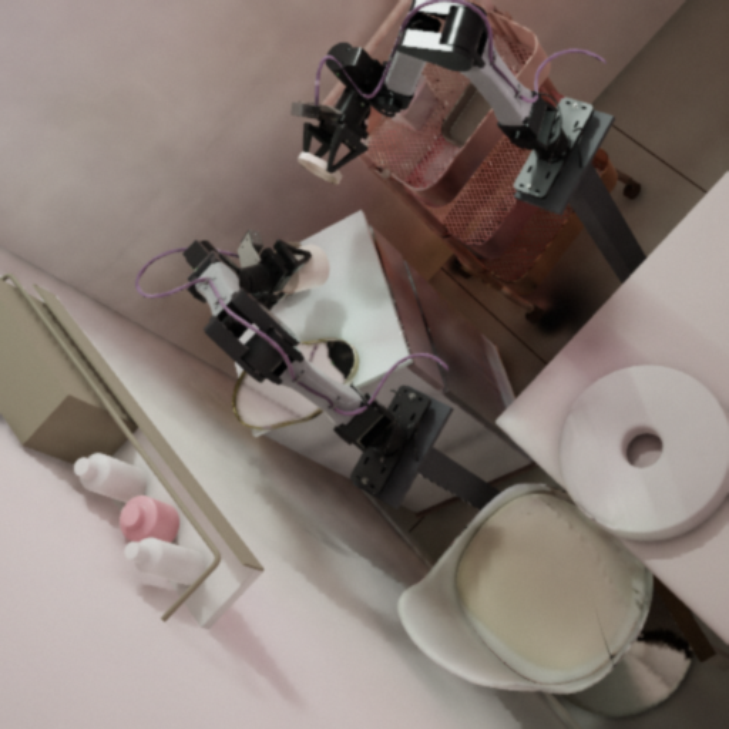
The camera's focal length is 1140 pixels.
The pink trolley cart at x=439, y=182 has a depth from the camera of 2.4 metres.
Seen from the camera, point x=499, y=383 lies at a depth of 2.8 metres.
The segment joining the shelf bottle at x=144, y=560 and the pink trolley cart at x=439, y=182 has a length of 1.2 metres.
